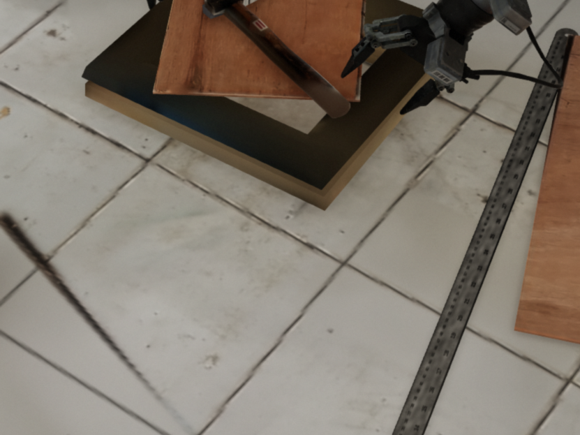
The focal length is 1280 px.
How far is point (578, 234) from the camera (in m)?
1.554
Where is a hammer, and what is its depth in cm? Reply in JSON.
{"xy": [273, 51], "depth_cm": 163.0}
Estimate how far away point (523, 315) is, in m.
1.478
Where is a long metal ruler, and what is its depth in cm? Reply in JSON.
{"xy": [441, 362], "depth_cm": 144.2}
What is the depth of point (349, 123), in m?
1.592
